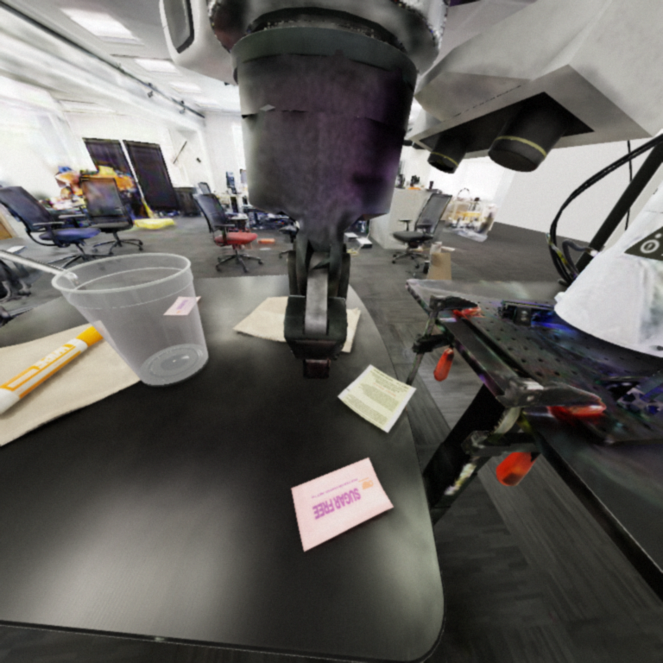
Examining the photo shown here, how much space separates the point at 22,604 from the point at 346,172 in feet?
0.851

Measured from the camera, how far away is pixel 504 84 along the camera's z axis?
72 mm

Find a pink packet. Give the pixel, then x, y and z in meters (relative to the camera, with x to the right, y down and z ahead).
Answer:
[344,496], at (0.009, 0.115, 0.154)

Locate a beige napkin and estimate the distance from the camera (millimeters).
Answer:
(93, 371), 238 millimeters

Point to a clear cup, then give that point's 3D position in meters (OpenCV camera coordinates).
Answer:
[169,334], at (-0.146, 0.003, 0.199)

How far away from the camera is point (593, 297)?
29.4 cm

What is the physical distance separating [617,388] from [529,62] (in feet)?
1.221

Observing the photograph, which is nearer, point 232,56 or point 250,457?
point 232,56

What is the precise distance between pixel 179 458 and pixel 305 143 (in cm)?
22.0

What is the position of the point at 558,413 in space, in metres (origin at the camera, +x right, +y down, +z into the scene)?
(0.259, 0.093, 0.251)

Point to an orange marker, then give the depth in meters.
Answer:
(53, 362), 0.229 meters

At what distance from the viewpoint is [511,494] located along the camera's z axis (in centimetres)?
103.0

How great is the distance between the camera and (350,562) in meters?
0.130

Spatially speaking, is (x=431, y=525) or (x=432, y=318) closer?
(x=431, y=525)

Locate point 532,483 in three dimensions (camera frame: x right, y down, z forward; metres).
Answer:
(0.975, 0.736, 1.074)

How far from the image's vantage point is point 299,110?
0.073m

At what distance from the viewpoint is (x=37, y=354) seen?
255mm

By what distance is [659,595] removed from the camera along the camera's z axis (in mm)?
150

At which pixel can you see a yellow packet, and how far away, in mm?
(384, 391), 231 mm

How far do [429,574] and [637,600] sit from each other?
4.755 feet

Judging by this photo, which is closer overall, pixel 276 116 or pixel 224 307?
pixel 276 116

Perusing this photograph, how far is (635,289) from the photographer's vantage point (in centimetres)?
25.9
